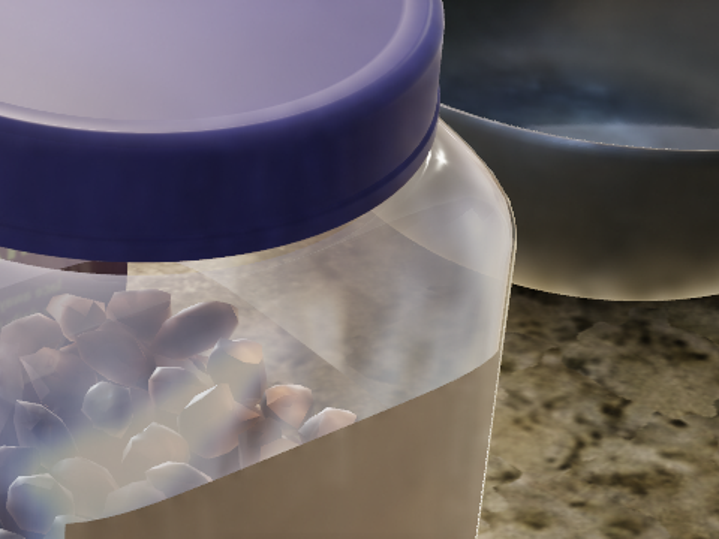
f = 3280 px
[request] From the camera, how far is pixel 90,244? Use a full sentence.
[reply] Pixel 90,244 appears at a camera distance of 53.4 cm.
[request] From the camera, how far is pixel 542,222? Use a full sentence.
[reply] Pixel 542,222 appears at a camera distance of 76.3 cm.
[request] From the camera, how far is pixel 354,168? Use a full sentence.
[reply] Pixel 354,168 appears at a camera distance of 54.9 cm.
